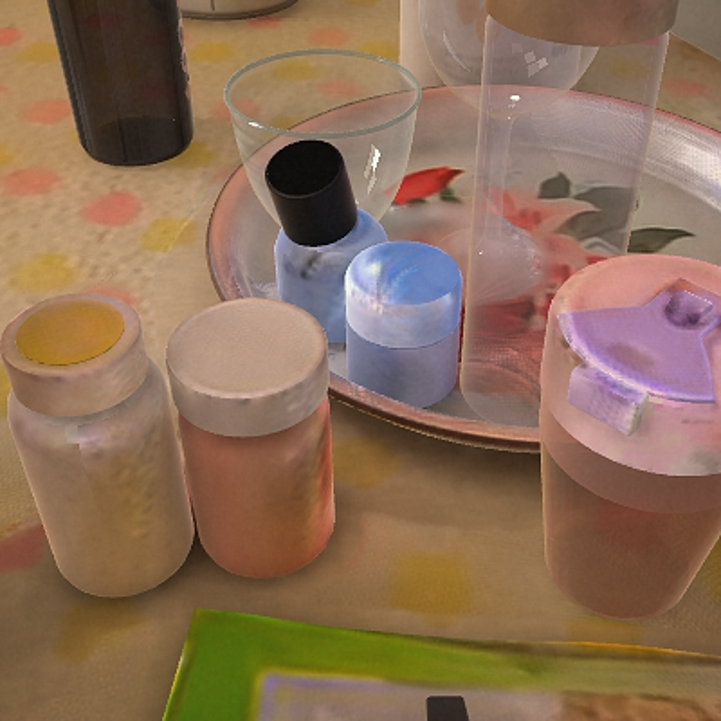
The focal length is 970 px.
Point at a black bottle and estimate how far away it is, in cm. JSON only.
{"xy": [145, 112], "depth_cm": 56.0}
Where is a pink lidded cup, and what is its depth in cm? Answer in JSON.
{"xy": [642, 568], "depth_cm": 32.0}
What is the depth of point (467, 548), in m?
0.373
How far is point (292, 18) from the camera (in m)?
0.768
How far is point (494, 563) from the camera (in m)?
0.368
